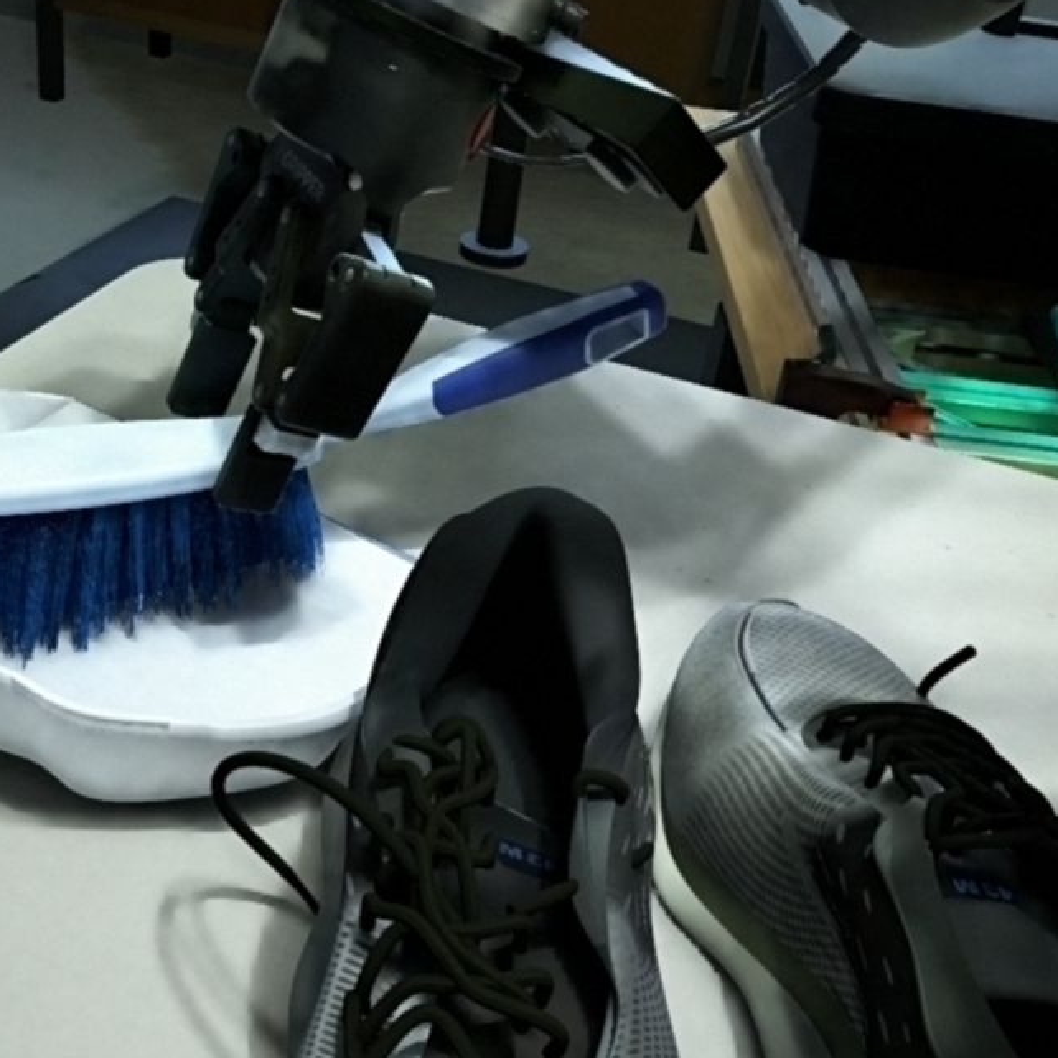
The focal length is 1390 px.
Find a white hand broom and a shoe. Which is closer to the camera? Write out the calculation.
White hand broom: pixel (137, 511), depth ≈ 47.9 cm
Shoe: pixel (424, 852), depth ≈ 29.6 cm
Depths: 29.6 < 47.9
Closer to the camera: shoe
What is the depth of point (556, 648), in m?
0.447
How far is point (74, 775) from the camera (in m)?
0.421
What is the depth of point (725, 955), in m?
0.403
